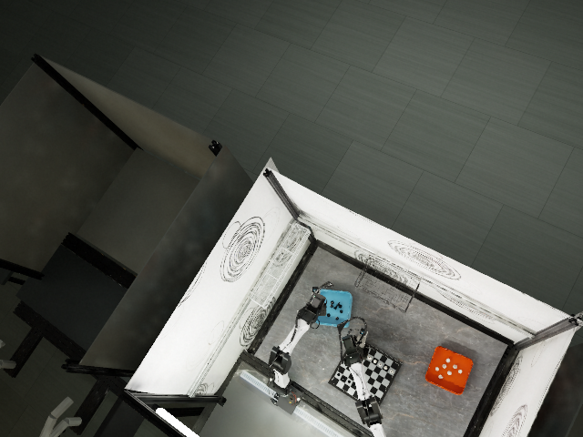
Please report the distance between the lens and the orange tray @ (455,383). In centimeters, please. About 247cm from the camera.
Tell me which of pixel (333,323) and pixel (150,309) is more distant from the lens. pixel (333,323)
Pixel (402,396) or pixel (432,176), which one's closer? Pixel (402,396) is in front.
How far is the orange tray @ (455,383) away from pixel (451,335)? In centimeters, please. Around 23cm, point to point.
